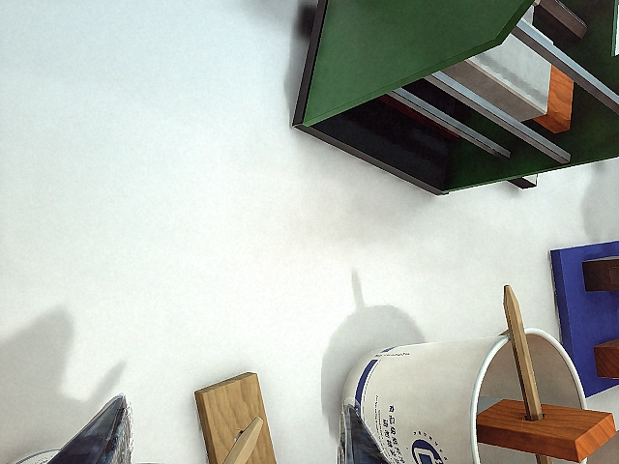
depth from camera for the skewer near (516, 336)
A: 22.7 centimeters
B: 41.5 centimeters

A

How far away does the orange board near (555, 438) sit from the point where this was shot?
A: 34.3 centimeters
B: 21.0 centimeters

B

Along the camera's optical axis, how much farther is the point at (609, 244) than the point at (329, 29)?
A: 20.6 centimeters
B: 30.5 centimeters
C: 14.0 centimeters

C

